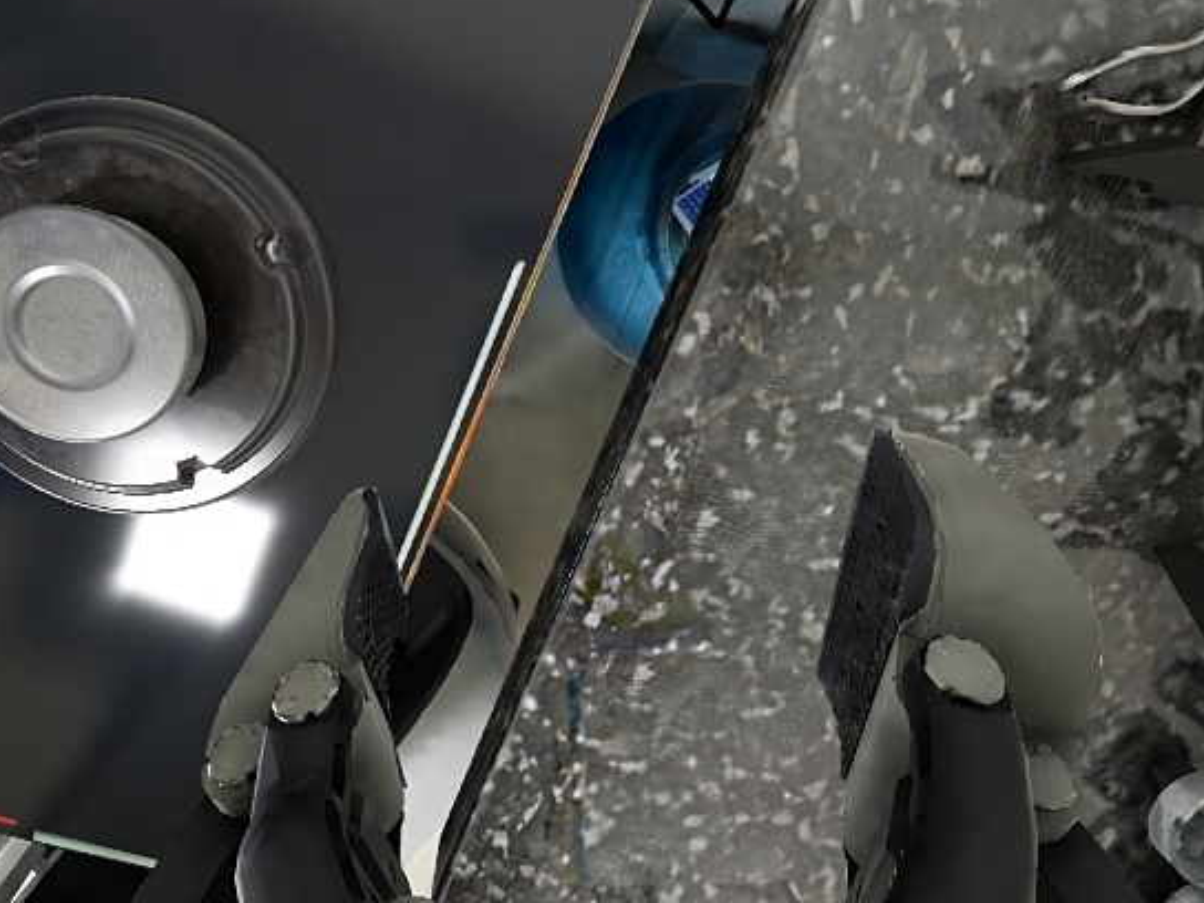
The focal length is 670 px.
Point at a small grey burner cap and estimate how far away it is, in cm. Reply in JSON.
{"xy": [80, 339], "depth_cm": 20.9}
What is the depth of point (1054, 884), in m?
0.070
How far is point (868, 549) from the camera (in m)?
0.100
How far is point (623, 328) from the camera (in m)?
0.781
